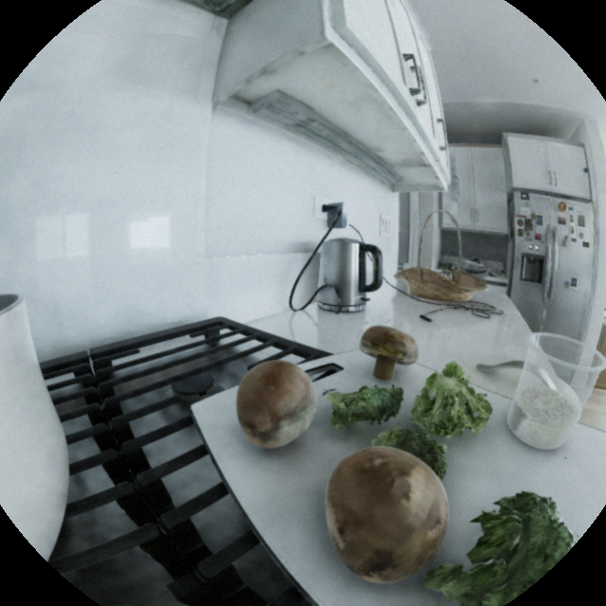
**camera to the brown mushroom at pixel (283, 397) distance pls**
Roughly 4.9 in.

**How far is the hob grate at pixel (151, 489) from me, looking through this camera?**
That's 4.0 in.

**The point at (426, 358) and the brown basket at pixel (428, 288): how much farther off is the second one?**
Close to 17.5 in.

